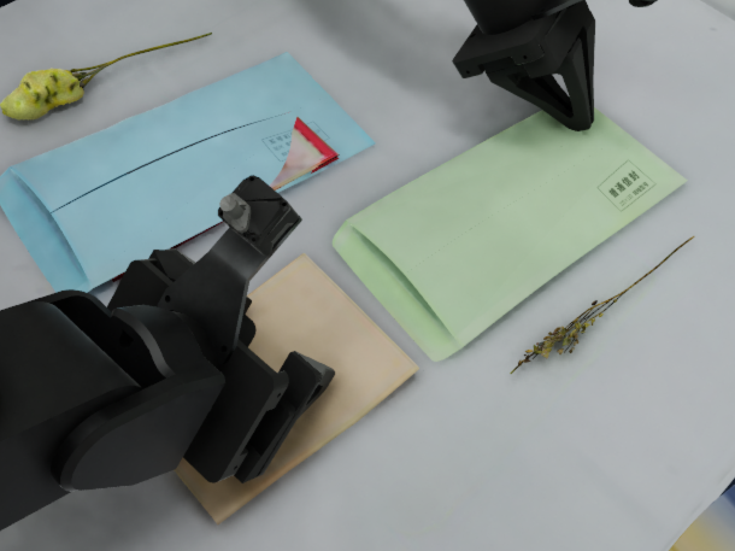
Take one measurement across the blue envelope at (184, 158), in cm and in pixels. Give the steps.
Real span ≈ 23.0 cm
Endpoints: (23, 242), (322, 88)
Apparent span = √((322 - 23)² + (242 - 88)²) = 336 px
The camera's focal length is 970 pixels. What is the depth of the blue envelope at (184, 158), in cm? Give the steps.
Distance from the camera = focal length · real span / apparent span = 970 · 23.0 / 336 = 66.4 cm
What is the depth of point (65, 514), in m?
0.499
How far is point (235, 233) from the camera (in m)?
0.457
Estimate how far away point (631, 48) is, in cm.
75.7
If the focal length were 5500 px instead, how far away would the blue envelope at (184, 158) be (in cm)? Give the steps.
Distance from the camera = focal length · real span / apparent span = 5500 · 23.0 / 336 = 376.5 cm
